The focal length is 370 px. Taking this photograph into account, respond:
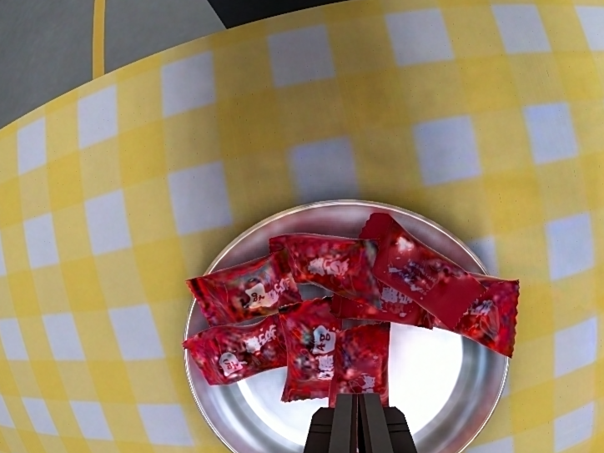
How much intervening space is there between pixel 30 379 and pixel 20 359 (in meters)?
0.014

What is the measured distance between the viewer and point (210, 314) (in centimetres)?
14.9

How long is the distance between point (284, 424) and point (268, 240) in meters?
0.089

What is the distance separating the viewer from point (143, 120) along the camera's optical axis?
0.532 feet

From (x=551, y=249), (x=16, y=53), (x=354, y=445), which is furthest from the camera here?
(x=16, y=53)

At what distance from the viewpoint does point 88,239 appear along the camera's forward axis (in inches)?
6.66

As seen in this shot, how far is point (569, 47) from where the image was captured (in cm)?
13.5

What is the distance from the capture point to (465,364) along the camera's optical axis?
146 mm

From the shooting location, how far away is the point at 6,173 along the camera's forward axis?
176mm

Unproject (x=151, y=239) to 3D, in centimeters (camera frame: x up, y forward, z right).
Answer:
(-0.7, 16.4, -7.1)

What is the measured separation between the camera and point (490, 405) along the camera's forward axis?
0.133 metres

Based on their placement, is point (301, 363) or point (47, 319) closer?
point (301, 363)

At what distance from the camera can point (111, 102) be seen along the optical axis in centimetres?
16.4

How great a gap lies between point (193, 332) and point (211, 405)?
37mm

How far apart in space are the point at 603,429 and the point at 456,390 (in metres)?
0.113

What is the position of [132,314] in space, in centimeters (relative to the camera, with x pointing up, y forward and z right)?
(-4.4, 16.8, -8.5)

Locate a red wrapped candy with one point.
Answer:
[218, 292]
